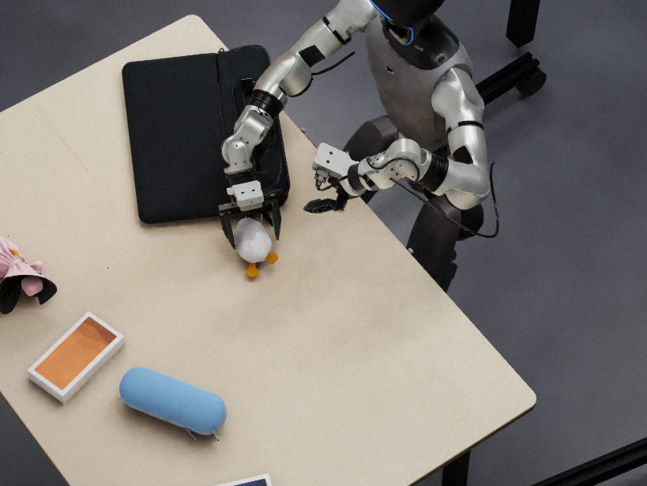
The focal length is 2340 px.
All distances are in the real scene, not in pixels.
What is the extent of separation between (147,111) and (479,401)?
2.961ft

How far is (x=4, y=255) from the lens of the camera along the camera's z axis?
4.367 metres

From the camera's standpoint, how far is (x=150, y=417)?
4255 millimetres

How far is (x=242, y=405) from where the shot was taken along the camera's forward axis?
427.0cm

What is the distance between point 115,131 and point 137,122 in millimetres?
54

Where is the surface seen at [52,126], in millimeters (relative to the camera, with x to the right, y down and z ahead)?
(-536, -230, 4634)

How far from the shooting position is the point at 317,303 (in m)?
4.398

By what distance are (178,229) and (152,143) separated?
0.634 feet

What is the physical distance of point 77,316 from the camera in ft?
14.368

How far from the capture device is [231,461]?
13.791 ft

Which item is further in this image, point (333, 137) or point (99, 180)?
point (333, 137)

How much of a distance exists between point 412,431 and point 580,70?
5.594 ft

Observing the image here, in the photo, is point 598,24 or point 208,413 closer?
point 208,413

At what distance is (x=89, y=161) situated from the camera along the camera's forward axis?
4.586 metres

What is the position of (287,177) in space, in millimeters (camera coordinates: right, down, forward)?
(-70, -126, 4509)

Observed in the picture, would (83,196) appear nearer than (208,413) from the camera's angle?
No

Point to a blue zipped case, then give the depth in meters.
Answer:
(167,407), 4.200 meters

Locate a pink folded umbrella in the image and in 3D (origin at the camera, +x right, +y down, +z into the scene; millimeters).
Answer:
(1, 254), at (-599, 21, 4365)

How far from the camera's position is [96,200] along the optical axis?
4.533 metres
